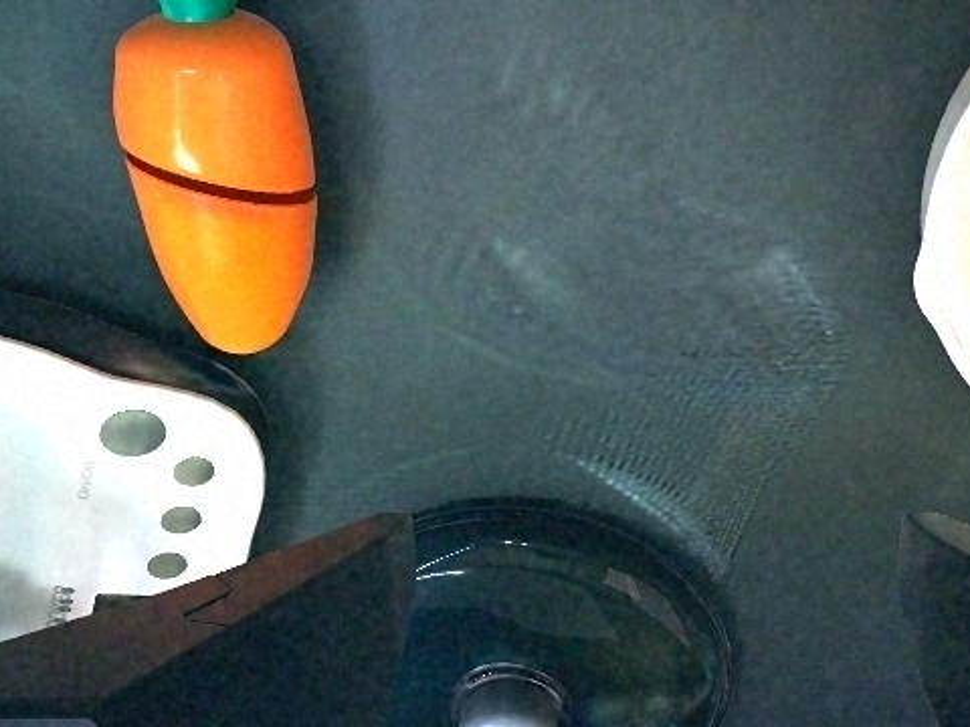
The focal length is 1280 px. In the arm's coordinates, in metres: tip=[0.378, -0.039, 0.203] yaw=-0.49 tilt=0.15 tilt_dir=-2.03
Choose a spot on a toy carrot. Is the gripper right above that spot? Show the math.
Toy carrot: pixel (215, 73)
Spot straight below the gripper: (649, 141)
Error right in the image ≈ -0.078 m
Error up in the image ≈ 0.027 m
Image right, in the arm's axes = (cos(yaw), sin(yaw)) = (cos(-0.49), sin(-0.49)) = (0.882, -0.471)
Image up, in the arm's axes = (-sin(yaw), cos(yaw)) = (0.471, 0.882)
Move = error right × image right + error up × image up = -0.078 × (0.882, -0.471) + 0.027 × (0.471, 0.882) = (-0.056, 0.061) m
New position = tip + move = (0.378, -0.039) + (-0.056, 0.061) = (0.322, 0.022) m
Distance to move = √((-0.056)² + 0.061²) = 0.083 m
Lined up (within 0.02 m)? 0.083 ≥ 0.02, so no
